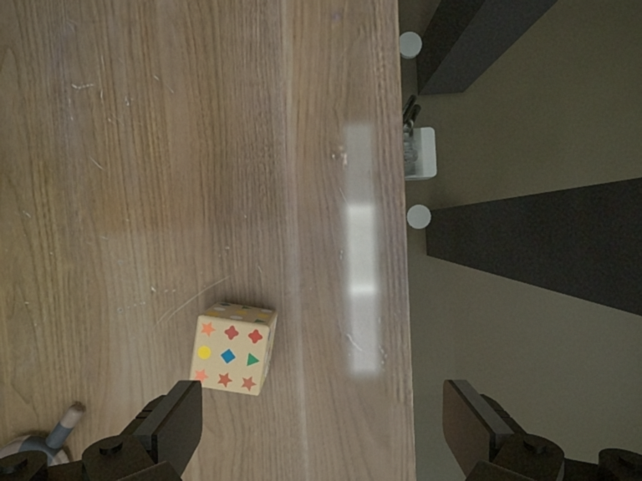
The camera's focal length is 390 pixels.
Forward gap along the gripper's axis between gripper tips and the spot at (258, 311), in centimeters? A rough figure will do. 20 centimeters
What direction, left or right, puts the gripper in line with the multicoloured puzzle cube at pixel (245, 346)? Left
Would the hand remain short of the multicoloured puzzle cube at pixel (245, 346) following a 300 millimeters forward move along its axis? Nope
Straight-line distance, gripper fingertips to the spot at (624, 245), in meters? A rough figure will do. 0.42 meters
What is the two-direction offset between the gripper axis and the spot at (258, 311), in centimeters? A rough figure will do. 6 centimeters to the left / 2 centimeters down
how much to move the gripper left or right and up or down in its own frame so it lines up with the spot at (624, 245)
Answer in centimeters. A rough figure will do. 32 centimeters to the right / 4 centimeters up
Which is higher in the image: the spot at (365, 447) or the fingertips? The fingertips
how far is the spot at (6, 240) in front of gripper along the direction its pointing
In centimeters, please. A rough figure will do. 22 centimeters
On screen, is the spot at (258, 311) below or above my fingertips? Above
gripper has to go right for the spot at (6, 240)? Nope
